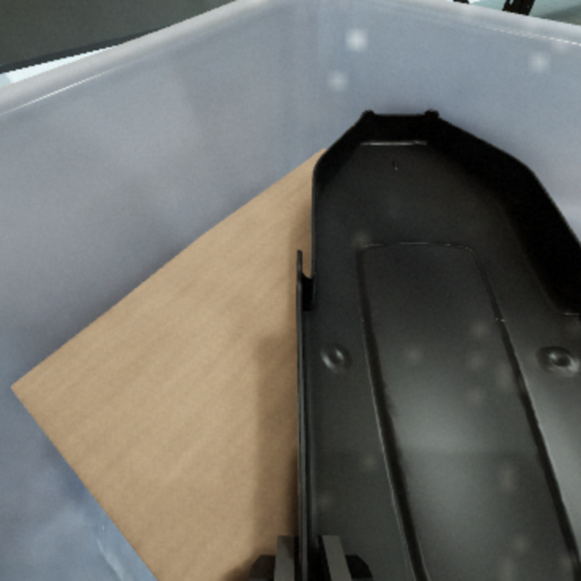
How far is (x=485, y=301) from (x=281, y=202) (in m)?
0.142

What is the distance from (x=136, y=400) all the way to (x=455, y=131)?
251 millimetres

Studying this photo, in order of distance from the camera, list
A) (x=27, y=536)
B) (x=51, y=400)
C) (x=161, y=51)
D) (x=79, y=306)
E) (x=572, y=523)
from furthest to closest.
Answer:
1. (x=27, y=536)
2. (x=79, y=306)
3. (x=161, y=51)
4. (x=51, y=400)
5. (x=572, y=523)

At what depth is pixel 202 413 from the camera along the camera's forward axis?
0.151 meters

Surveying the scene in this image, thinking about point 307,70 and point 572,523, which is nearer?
point 572,523

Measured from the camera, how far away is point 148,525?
0.412 feet

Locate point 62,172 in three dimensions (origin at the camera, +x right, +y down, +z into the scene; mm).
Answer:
(-112, -57, 164)

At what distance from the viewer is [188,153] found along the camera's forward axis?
0.706 feet

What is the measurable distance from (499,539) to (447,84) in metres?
0.248

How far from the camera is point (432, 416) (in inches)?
5.53

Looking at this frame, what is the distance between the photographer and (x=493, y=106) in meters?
0.213

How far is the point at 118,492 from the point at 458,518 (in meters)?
0.134

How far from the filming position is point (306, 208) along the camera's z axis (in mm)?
231

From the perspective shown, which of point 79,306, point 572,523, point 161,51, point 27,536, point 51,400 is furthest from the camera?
point 27,536

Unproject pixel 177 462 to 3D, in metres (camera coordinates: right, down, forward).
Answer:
(-0.049, 0.074, 0.139)

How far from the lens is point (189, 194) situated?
0.230 m

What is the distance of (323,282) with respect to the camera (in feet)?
0.588

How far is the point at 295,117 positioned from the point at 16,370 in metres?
0.264

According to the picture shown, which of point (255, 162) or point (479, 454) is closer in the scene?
point (479, 454)

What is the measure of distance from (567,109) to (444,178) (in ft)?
0.224

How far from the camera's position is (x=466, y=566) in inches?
4.33

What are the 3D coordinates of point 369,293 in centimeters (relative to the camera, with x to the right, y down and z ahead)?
(4.2, 0.2, 17.9)

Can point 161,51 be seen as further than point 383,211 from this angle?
No
